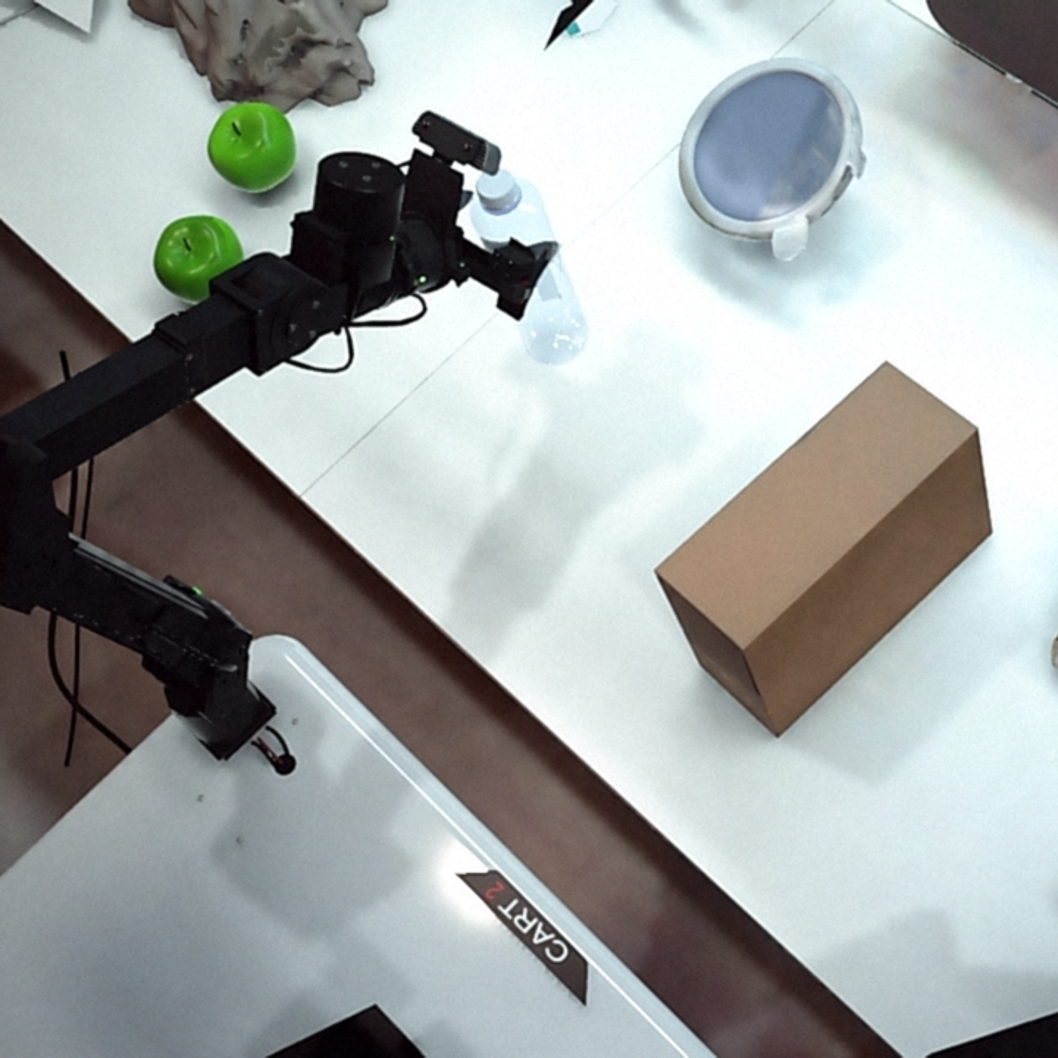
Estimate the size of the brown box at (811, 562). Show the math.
True size: about 27.5 cm
Opposite edges: (702, 667), (963, 417)
Size in the image = sqrt((963 - 702)^2 + (667 - 417)^2) = 361 px
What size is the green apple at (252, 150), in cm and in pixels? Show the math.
True size: about 8.1 cm
Opposite edges: (252, 102), (252, 192)
Size in the image = 192 - 102 = 90 px
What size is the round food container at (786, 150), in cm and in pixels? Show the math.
True size: about 16.3 cm
Opposite edges: (711, 227), (833, 73)
Size in the image = sqrt((833 - 711)^2 + (227 - 73)^2) = 196 px
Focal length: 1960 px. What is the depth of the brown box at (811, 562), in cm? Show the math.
Distance from the camera = focal length * true size / size in the image = 1960 * 27.5 / 361 = 149.3 cm
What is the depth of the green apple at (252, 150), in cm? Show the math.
Distance from the camera = focal length * true size / size in the image = 1960 * 8.1 / 90 = 176.4 cm
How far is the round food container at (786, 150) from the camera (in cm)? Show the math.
Distance from the camera = focal length * true size / size in the image = 1960 * 16.3 / 196 = 163.0 cm
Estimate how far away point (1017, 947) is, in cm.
140.2
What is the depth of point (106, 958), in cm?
151.9
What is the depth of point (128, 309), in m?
1.80
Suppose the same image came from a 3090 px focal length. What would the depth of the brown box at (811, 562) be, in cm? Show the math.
Distance from the camera = focal length * true size / size in the image = 3090 * 27.5 / 361 = 235.4 cm
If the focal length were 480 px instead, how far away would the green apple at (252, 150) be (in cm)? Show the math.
Distance from the camera = focal length * true size / size in the image = 480 * 8.1 / 90 = 43.2 cm
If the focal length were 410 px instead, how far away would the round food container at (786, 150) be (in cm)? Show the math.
Distance from the camera = focal length * true size / size in the image = 410 * 16.3 / 196 = 34.1 cm
